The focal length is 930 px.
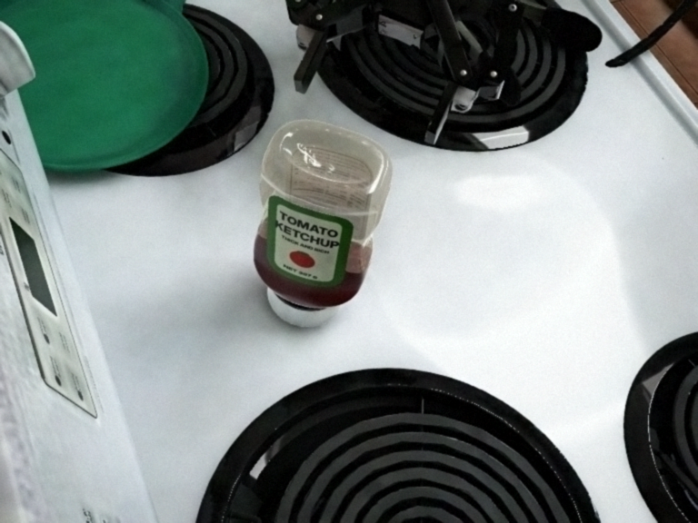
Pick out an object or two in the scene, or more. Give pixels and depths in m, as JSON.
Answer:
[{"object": "tomato ketchup bottle", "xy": [334, 222], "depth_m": 0.528}]

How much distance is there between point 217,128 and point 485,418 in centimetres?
31.7

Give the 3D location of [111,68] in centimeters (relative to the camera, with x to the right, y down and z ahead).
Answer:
(-18.1, -14.7, 71.1)

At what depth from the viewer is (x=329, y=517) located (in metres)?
0.545

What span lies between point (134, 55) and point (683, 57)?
5.808 ft

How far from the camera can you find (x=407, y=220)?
69.1cm

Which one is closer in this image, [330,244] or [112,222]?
[330,244]

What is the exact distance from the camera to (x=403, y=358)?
62.2cm

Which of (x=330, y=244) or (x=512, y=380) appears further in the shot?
(x=512, y=380)

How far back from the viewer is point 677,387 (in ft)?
2.133

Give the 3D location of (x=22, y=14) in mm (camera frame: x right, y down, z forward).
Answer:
(-254, -192, 727)

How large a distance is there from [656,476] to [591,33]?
0.384m

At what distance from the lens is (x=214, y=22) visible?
0.760 metres

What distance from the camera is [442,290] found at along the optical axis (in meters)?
0.660

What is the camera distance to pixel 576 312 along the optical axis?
2.177 ft

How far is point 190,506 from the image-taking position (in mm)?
547

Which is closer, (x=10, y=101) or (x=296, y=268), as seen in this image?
(x=10, y=101)

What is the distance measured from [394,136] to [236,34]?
159mm
